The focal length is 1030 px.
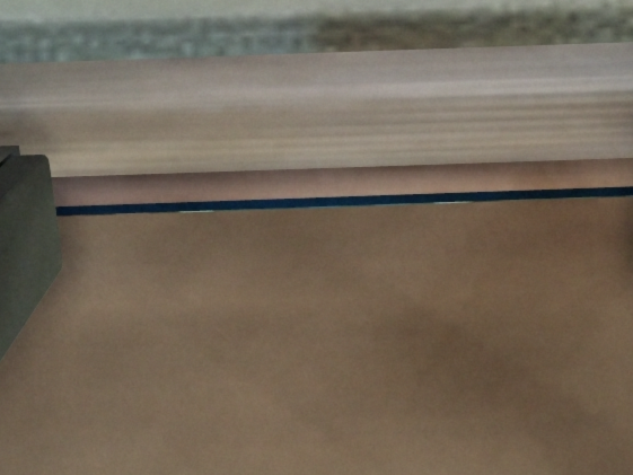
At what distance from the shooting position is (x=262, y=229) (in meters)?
0.110

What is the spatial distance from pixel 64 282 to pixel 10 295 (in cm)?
2.4

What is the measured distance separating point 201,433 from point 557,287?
0.039 m

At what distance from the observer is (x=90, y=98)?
0.092 m

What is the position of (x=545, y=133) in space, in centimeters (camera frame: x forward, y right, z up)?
(10.1, 2.3, 1.0)

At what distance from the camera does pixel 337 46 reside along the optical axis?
7.7 cm

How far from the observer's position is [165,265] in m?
0.109

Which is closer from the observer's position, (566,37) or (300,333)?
(566,37)

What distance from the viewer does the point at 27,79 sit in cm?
8.8

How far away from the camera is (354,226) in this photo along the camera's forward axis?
10.9cm

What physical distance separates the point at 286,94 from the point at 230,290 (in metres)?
0.025

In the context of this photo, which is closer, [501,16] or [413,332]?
[501,16]

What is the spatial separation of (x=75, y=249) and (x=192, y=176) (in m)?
0.015

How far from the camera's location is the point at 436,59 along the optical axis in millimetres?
86

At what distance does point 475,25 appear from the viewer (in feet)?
0.251

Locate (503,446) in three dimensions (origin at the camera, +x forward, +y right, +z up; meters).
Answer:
(0.102, 0.019, -0.021)

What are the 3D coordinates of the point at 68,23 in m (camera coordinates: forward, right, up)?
(0.078, -0.019, 0.016)

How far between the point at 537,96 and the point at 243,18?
0.030 m

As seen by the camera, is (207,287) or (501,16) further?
(207,287)

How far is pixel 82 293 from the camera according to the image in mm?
109
